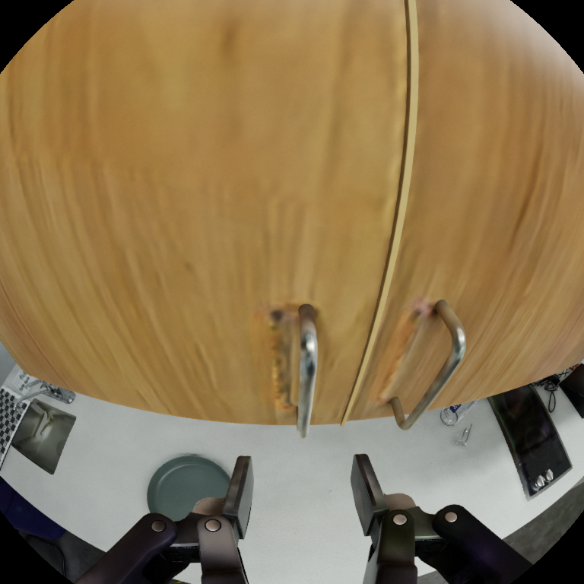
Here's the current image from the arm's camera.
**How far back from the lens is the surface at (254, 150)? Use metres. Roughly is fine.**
Roughly 0.08m

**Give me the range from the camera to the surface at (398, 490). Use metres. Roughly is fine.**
Roughly 0.48m

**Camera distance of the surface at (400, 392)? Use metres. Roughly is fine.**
Roughly 0.18m

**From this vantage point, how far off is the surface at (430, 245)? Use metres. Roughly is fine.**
Roughly 0.11m

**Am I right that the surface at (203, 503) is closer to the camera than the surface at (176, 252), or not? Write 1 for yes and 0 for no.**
1

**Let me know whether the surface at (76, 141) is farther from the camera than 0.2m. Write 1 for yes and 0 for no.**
0

